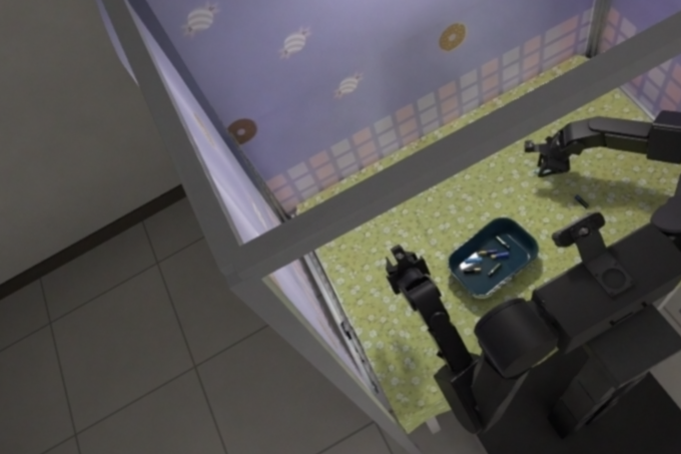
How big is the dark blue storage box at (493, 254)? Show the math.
Actual span ≈ 23.6 cm
Edge pixels: (460, 282), (525, 229)
Span in pixels = √((525 - 460)² + (282 - 229)²) = 84 px
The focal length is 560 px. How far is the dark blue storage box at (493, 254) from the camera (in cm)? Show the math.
Distance = focal length × actual span / span in pixels = 560 × 23.6 / 84 = 157.3 cm
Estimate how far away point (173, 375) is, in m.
2.481
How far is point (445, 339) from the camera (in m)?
1.283
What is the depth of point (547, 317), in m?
1.043
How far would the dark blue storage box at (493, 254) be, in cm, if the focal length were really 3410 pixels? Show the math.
Distance = focal length × actual span / span in pixels = 3410 × 23.6 / 84 = 958.0 cm
